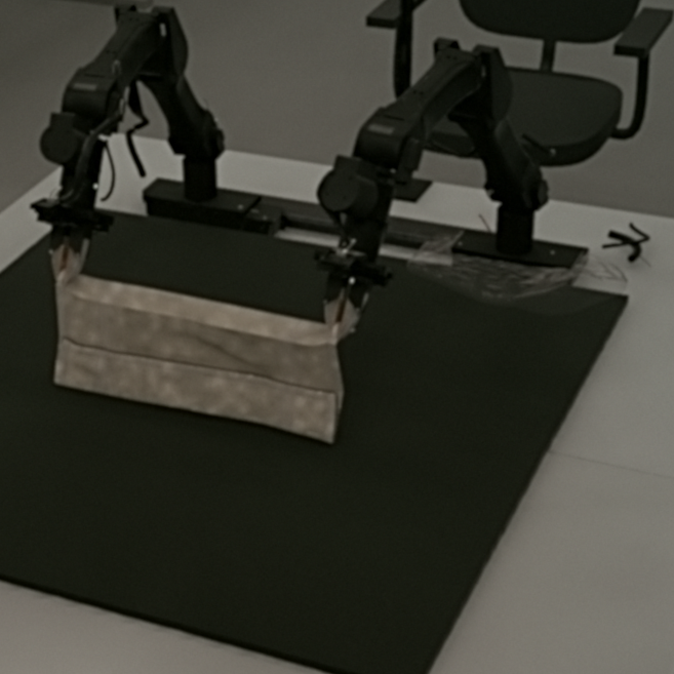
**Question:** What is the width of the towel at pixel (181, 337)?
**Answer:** 0.5 ft

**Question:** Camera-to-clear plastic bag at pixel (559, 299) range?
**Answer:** 8.4 ft

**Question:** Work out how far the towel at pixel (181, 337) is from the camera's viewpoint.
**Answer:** 7.8 ft

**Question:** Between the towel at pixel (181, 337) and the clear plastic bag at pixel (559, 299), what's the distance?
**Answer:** 2.0 ft

